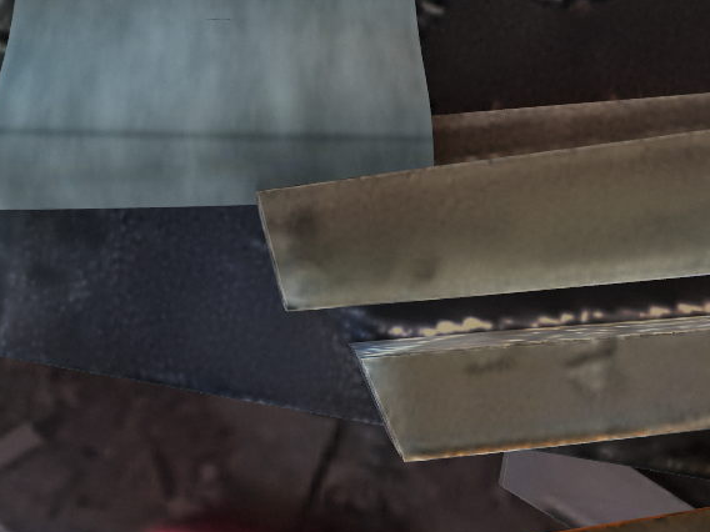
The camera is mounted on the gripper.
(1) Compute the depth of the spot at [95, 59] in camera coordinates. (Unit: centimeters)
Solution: Approximately 30 cm.
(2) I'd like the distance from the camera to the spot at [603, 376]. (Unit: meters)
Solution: It's roughly 0.29 m from the lens.
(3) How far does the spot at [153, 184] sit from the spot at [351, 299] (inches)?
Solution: Best guess: 2 in.
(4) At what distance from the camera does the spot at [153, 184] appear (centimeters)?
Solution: It's roughly 27 cm from the lens.
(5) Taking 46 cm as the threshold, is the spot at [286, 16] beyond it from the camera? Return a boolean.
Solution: false
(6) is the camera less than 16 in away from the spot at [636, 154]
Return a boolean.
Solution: true
